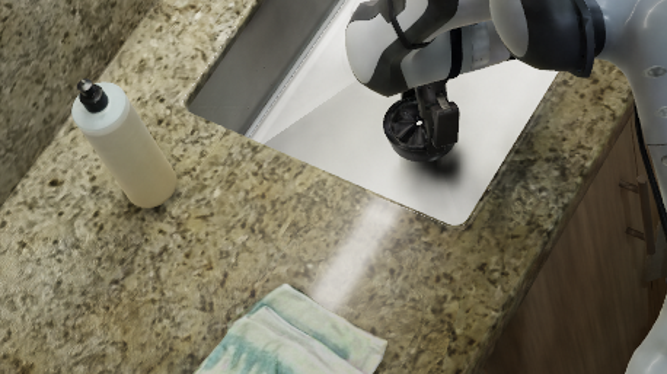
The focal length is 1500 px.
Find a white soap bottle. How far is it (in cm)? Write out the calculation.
Pixel: (112, 138)
Edge pixels: (102, 161), (148, 131)
Apparent size = √((148 - 102)² + (161 - 131)²) = 55 px
True size ≈ 6.0 cm
Depth = focal length · true size / apparent size = 1500 · 6.0 / 55 = 163.6 cm
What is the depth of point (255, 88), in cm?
192.2
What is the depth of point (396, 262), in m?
1.61
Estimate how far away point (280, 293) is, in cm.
161.5
